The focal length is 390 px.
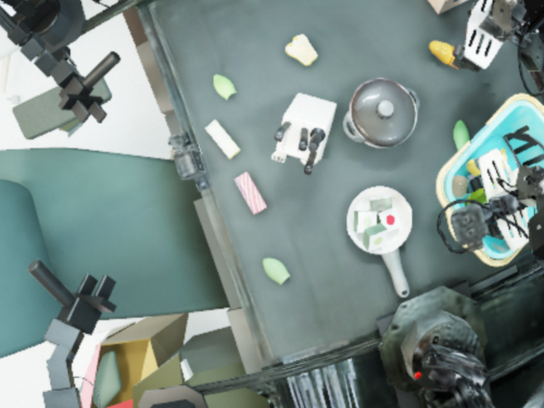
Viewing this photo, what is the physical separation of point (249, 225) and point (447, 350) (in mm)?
421

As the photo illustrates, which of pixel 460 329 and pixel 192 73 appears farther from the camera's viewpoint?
pixel 192 73

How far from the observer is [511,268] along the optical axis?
2.216 feet

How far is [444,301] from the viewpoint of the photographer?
25.76 inches

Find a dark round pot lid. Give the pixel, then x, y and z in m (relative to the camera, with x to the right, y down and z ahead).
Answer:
(371, 104), at (0.175, -0.166, 0.644)

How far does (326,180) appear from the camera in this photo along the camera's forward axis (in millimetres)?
719

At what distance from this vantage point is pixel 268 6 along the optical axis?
737 mm

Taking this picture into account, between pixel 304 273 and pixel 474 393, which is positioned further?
pixel 304 273

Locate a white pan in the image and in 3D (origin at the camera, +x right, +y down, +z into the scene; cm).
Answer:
(396, 270), at (22.5, 11.8, 67.0)

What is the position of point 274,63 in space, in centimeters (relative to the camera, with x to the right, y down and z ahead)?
(1.1, -27.5, 73.3)

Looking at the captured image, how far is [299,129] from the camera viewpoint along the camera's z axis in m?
0.596

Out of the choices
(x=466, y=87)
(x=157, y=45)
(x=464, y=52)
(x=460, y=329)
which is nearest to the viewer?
(x=464, y=52)

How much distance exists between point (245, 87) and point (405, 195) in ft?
1.209

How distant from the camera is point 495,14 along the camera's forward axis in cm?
45.3

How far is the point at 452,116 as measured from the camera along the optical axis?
0.696 m

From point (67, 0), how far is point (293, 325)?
902 mm

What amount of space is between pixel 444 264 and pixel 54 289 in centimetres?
66.2

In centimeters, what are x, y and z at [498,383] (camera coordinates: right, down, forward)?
(51.8, 39.2, 71.0)

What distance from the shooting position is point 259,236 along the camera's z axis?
728mm
